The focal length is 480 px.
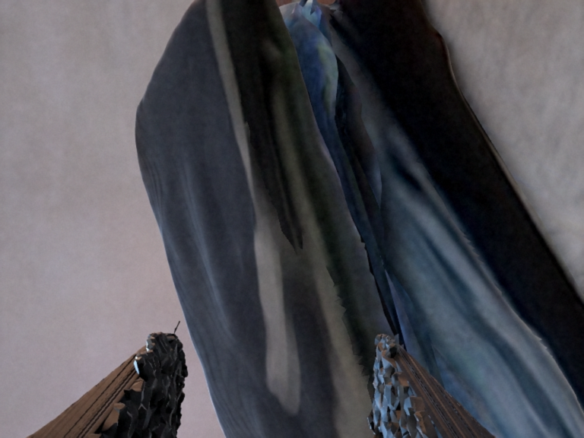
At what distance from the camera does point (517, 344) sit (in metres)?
0.232

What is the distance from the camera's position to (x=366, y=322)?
0.199 metres

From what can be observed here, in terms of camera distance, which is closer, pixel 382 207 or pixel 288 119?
pixel 288 119

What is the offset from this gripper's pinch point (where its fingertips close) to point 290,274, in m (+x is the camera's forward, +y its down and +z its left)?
(0.113, -0.004, -0.003)

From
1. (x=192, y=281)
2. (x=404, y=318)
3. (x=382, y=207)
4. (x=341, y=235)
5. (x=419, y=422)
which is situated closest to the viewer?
(x=419, y=422)

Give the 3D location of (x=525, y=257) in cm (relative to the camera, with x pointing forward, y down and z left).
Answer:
(24.7, 2.0, -12.1)

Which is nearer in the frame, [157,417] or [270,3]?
[157,417]

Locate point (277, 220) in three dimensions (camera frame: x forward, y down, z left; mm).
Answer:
(210, 1, 7)

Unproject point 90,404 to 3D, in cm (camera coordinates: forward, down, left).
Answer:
(6.7, 2.6, 2.8)

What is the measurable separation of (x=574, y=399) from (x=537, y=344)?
0.028 metres

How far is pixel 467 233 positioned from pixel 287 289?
10.9cm

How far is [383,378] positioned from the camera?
0.282ft

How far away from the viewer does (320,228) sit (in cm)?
20.2

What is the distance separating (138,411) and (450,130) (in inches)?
9.13

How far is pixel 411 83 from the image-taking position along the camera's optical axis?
0.891 feet

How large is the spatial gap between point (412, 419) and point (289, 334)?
0.521ft

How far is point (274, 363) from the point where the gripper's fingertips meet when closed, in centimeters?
15.8

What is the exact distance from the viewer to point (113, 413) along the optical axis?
6.5cm

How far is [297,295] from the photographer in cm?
21.1

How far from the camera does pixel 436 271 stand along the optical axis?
248 mm

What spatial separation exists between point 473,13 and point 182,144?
0.587ft

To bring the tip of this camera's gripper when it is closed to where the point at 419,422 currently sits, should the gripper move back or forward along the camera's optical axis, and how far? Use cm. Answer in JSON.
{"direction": "back", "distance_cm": 3.3}

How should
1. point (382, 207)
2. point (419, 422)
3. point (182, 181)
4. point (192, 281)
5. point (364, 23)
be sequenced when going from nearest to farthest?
point (419, 422) → point (382, 207) → point (364, 23) → point (182, 181) → point (192, 281)

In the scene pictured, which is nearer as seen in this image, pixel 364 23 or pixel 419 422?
pixel 419 422

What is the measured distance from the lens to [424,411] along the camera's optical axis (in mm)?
68

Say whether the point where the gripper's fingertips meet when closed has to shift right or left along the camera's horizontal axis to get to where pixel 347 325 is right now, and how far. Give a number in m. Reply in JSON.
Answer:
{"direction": "right", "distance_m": 0.026}
